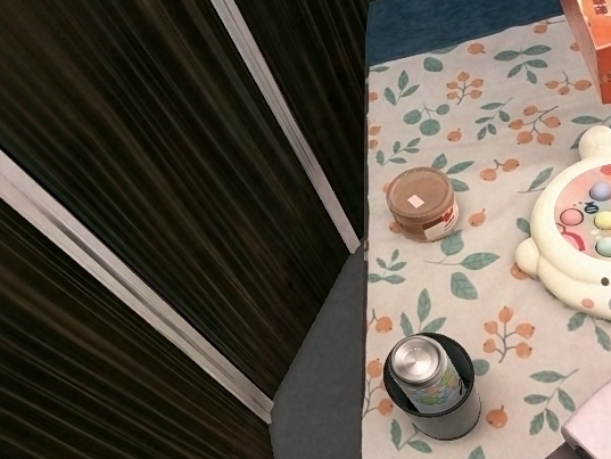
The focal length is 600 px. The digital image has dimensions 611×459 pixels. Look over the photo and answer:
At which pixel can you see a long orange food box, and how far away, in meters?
(592, 1), 0.722 meters

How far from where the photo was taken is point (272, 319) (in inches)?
59.74

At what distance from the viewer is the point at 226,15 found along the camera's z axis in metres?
1.13

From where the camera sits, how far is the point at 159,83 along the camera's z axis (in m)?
1.04

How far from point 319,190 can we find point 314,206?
45 mm

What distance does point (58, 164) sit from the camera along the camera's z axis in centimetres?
90.6

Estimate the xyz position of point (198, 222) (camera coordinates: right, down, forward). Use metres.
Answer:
(-0.221, -0.014, 1.208)

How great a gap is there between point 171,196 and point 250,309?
41.2 cm

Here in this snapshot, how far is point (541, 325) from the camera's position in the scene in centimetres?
74.1

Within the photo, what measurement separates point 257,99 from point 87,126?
1.436ft

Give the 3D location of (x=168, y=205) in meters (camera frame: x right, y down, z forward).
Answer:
(-0.264, -0.046, 1.128)

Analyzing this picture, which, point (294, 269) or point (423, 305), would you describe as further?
point (294, 269)

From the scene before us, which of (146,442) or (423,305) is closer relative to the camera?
(423,305)

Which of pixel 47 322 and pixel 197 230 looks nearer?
pixel 47 322

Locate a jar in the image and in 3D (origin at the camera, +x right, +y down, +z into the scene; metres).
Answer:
(448, 222), at (0.187, -0.010, 0.832)

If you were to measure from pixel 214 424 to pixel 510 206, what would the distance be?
745mm

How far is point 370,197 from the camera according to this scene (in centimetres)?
93.1

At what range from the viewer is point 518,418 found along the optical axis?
69.3cm

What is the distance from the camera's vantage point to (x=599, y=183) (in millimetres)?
750
